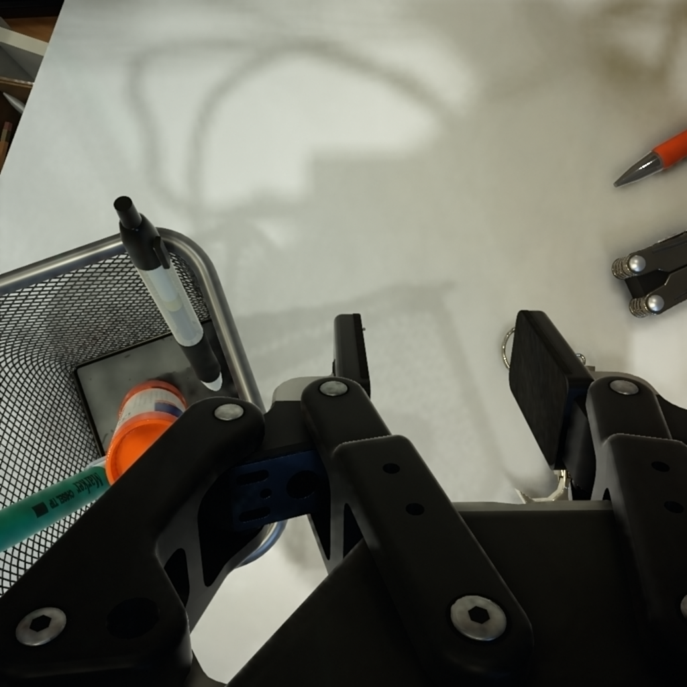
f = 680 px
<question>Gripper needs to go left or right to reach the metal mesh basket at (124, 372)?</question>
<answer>left</answer>
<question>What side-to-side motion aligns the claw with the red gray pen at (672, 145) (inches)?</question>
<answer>right: 5.0 in</answer>
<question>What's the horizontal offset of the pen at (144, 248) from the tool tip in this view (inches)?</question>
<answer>left: 3.0 in</answer>
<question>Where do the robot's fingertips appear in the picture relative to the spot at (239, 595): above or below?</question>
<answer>above</answer>
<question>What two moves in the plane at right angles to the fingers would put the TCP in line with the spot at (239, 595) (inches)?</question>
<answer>left: 2.6 in; down: 6.1 in</answer>
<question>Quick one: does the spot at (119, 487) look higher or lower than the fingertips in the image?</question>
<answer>lower</answer>
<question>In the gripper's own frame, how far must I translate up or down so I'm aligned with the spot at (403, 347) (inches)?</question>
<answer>down: 2.4 in</answer>
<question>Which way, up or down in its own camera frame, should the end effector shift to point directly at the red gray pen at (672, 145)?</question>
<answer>up</answer>
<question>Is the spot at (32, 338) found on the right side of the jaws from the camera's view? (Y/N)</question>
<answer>N</answer>
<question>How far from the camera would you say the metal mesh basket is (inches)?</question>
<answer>11.8 in</answer>
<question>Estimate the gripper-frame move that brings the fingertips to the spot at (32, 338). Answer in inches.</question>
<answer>left: 5.2 in; down: 1.3 in; forward: 2.9 in</answer>
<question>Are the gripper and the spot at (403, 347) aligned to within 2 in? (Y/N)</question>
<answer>N</answer>
